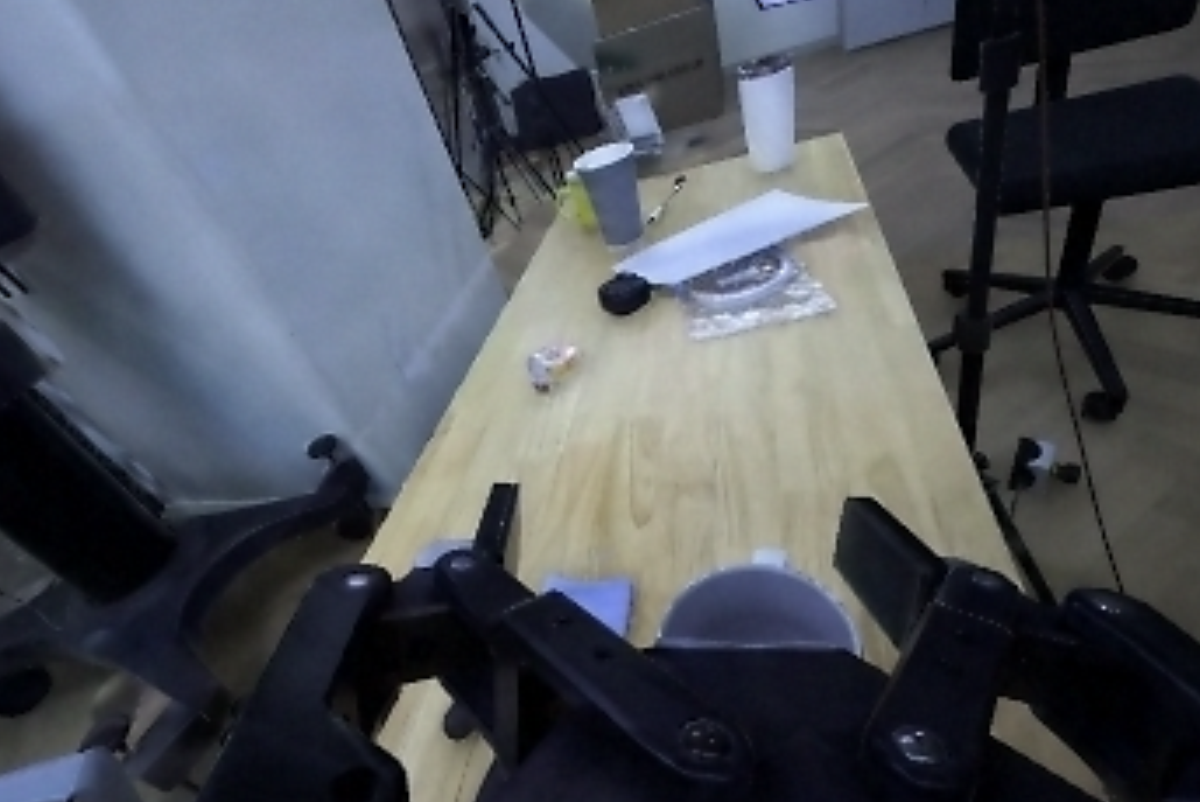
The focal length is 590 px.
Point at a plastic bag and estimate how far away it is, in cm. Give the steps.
Position in the image: (764, 271)
Edge pixels: (681, 304), (807, 275)
Apparent size = sqrt((807 - 681)**2 + (304 - 275)**2) = 129 px
Physical size ~ 14.8 cm
Distance = focal length * physical size / apparent size = 590 * 14.8 / 129 = 67.7 cm
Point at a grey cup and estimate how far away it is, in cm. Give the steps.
Position in the image: (600, 180)
Edge pixels: (602, 147), (619, 252)
Apparent size = sqrt((619 - 602)**2 + (252 - 147)**2) = 106 px
Physical size ~ 15.8 cm
Distance = focal length * physical size / apparent size = 590 * 15.8 / 106 = 87.9 cm
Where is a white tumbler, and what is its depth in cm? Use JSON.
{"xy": [767, 155], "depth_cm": 96.6}
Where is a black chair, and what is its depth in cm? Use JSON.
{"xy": [1110, 152], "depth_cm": 108.8}
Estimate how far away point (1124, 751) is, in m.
0.103
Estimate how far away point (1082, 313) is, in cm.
129.8
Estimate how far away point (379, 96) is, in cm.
174.1
